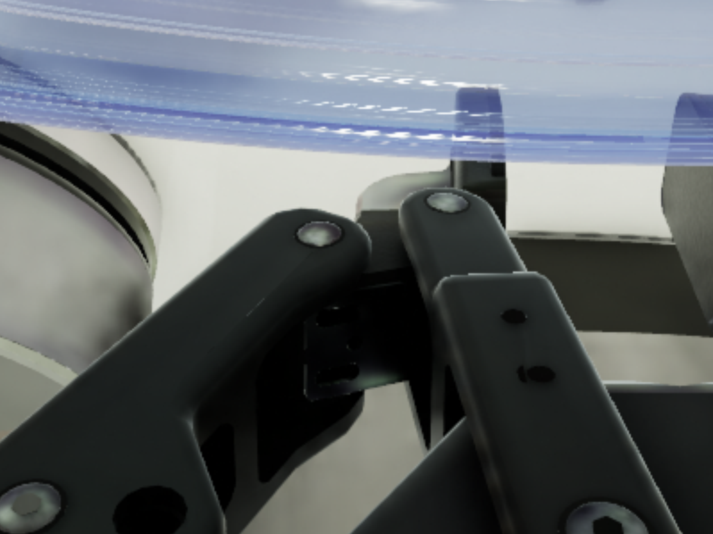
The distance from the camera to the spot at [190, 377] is 9.8 cm.
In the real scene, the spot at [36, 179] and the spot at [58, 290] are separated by 2.5 cm, point to point.
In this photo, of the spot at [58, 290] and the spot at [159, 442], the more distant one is the spot at [58, 290].
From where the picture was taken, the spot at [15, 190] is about 22.7 cm away.
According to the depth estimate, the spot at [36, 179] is 23.3 cm from the camera.
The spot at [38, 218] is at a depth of 23.0 cm.
